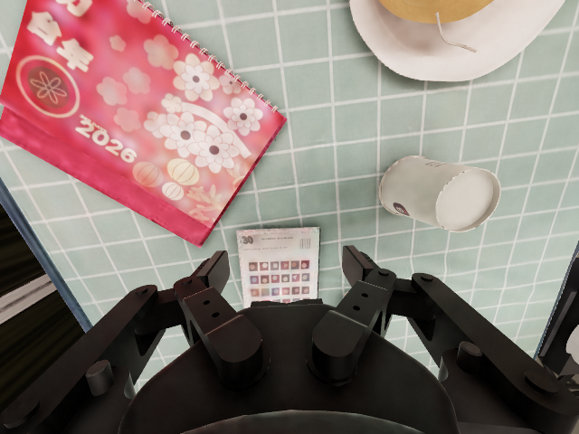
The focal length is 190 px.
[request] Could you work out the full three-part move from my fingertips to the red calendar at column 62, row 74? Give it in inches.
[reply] Left by 7.7 inches / up by 5.8 inches / forward by 2.4 inches
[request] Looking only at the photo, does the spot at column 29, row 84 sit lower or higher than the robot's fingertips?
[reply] Higher
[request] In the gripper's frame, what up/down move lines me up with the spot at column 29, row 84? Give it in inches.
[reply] Up by 5.5 inches
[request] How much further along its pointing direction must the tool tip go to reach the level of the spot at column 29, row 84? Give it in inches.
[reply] About 2.4 inches
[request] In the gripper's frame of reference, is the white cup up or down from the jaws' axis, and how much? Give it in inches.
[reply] Up by 1.4 inches
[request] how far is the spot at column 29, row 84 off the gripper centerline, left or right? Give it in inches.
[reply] Left by 8.9 inches
